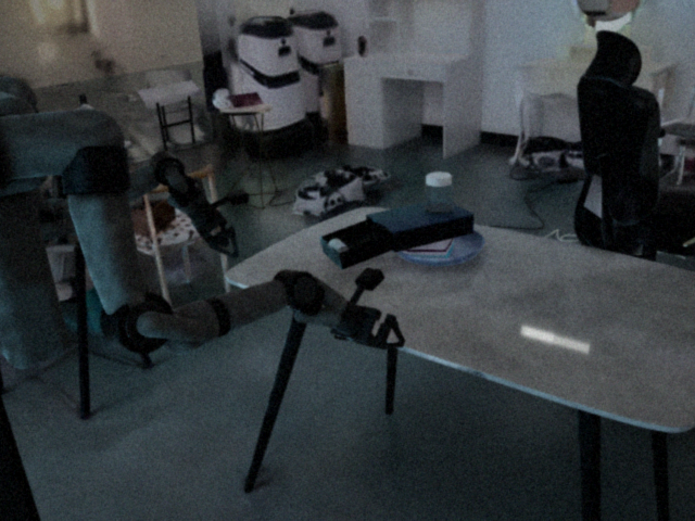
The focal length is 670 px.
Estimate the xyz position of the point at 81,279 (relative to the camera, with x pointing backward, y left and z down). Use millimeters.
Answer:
(-2306, 912, 65)

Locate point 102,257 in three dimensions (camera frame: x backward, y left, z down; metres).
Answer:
(-0.914, 0.333, -0.004)

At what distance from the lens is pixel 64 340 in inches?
42.61

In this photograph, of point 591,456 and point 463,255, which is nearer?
point 591,456

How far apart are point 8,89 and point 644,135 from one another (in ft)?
6.770

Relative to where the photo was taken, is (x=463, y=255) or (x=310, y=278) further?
(x=463, y=255)

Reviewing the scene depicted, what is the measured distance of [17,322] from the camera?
102.3 cm

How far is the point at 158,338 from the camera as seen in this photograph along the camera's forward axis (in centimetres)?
96.5

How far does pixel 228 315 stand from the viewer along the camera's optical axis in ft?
3.421

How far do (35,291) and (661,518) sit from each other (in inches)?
65.04

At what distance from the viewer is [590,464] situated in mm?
1325

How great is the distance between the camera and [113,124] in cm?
90.6

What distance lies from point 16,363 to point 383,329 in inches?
23.91

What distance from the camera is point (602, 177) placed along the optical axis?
2.596 metres

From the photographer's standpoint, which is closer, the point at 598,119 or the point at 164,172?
the point at 164,172

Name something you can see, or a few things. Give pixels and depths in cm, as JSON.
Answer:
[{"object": "black office chair", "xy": [610, 218], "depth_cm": 264.0}, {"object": "dark blue box", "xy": [387, 237], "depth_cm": 167.8}, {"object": "blue plate", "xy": [466, 253], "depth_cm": 177.6}]

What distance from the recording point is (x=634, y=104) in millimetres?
2417

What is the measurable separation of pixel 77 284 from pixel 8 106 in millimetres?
1493
